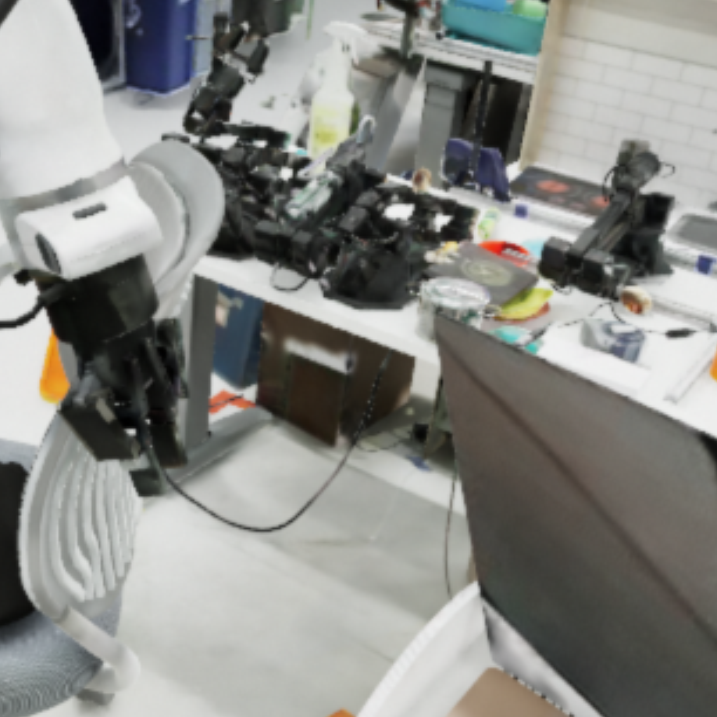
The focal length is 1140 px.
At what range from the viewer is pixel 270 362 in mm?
2628

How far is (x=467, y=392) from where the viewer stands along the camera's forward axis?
0.791 meters

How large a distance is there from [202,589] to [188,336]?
19.58 inches

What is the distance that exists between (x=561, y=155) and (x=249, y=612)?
1162 millimetres

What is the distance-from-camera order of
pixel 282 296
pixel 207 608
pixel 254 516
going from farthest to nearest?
pixel 254 516, pixel 207 608, pixel 282 296

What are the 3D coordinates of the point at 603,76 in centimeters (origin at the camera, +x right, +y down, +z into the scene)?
(48.6, -56.0, 238.0)

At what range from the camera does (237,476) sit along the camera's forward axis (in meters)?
2.444

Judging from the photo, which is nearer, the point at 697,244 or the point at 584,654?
the point at 584,654

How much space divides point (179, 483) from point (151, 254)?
1231 mm

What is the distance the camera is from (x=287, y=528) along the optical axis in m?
2.304

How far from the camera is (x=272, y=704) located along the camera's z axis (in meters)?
1.870

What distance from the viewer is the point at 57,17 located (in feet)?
2.214

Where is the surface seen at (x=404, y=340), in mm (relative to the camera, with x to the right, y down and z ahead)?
(66, -25, 1675)

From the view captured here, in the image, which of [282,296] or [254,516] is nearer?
[282,296]

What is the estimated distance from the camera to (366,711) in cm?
70.4

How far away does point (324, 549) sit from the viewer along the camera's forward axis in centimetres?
225.8

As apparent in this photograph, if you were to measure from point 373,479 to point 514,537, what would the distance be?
68.36 inches
